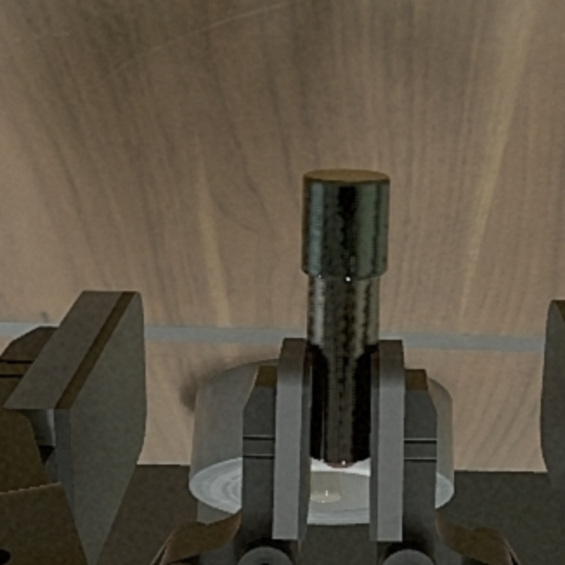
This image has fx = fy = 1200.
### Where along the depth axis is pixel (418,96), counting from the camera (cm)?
around 38.7 centimeters

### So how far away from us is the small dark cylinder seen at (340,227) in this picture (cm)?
around 23.5 centimeters

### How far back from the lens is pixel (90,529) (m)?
around 0.132 meters

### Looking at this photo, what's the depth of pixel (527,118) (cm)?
around 39.6 centimeters

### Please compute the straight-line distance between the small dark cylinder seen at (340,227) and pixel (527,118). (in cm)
around 18.1 centimeters

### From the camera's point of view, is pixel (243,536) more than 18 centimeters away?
yes

